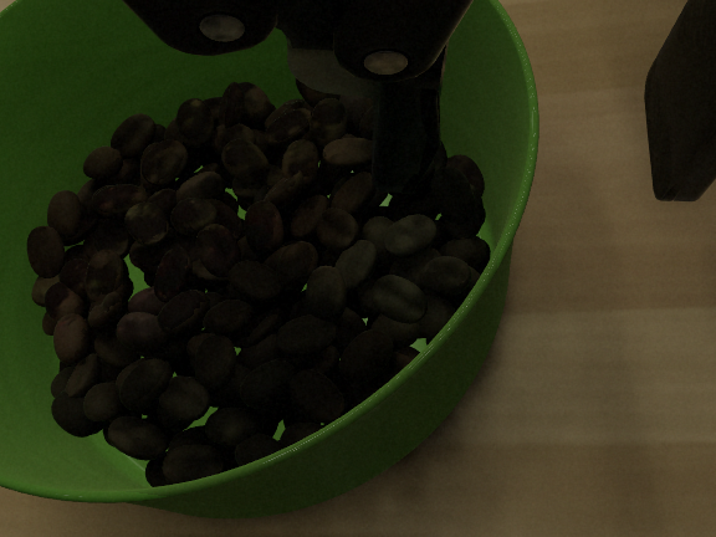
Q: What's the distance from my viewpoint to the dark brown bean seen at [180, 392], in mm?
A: 191 mm from the camera.
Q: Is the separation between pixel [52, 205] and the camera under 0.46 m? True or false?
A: true
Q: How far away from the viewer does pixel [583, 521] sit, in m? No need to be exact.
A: Approximately 0.18 m.
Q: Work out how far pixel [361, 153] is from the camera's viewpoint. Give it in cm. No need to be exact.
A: Close to 21 cm.
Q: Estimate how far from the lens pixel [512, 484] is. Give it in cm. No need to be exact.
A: Pixel [512, 484] sits about 19 cm away.
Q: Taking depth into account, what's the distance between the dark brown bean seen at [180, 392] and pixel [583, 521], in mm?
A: It's about 73 mm.
